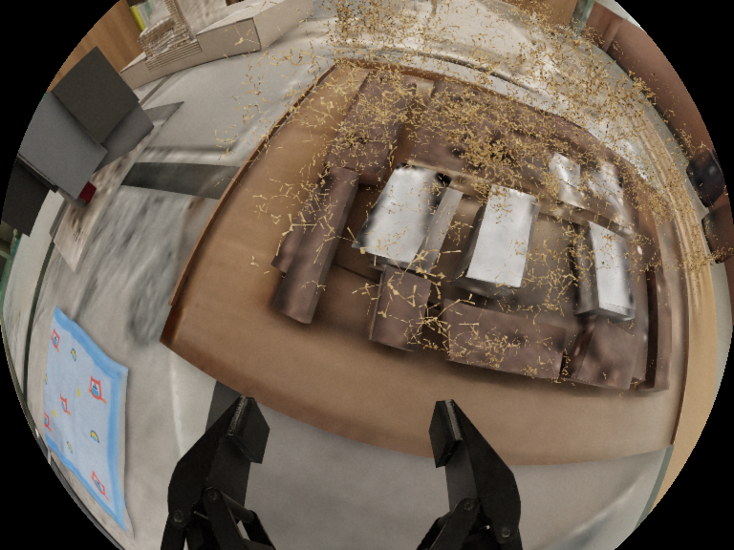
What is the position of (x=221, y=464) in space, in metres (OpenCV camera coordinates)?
(-0.051, 0.066, 0.061)

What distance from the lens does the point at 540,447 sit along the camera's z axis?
0.141 m

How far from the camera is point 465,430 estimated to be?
0.075 m

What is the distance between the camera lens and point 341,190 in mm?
179

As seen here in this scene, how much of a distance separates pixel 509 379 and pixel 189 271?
283mm

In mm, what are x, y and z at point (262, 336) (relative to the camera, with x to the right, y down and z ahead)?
(-78, 46, 175)

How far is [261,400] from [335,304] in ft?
0.303

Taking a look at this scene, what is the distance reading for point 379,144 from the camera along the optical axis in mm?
198

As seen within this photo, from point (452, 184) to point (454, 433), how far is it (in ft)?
0.590

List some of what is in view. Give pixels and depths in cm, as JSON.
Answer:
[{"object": "brown architectural model", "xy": [458, 287], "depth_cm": 17.8}, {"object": "light blue towel", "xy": [94, 367], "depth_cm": 16.4}]

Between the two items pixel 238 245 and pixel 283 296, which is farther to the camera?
pixel 238 245

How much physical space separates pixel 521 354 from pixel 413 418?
8.5 cm

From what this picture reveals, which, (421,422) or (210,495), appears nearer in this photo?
(210,495)

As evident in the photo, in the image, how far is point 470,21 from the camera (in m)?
0.326

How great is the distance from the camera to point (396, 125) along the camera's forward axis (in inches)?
8.17

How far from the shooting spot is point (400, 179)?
0.562ft

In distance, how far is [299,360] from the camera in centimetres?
17.0

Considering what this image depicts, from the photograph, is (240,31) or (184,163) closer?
(184,163)
